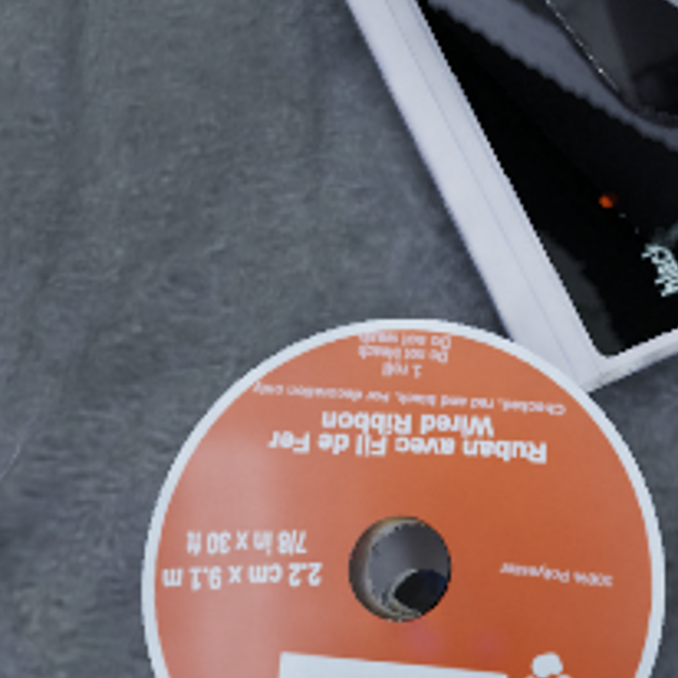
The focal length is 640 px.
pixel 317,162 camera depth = 23.4 centimetres.
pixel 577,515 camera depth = 11.1 centimetres.
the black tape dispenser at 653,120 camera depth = 14.5 centimetres.
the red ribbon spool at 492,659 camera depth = 10.6 centimetres.
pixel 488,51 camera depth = 20.2 centimetres.
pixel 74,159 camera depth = 25.6 centimetres.
